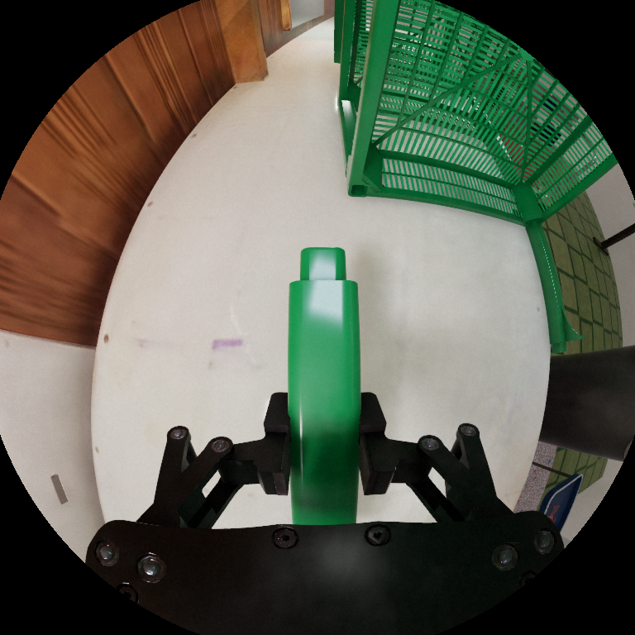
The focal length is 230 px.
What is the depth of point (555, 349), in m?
0.179
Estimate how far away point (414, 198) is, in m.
0.212
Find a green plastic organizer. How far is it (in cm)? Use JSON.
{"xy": [368, 155], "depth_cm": 19.1}
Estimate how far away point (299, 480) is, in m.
0.060
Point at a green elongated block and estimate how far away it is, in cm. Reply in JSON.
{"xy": [330, 346], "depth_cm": 6.9}
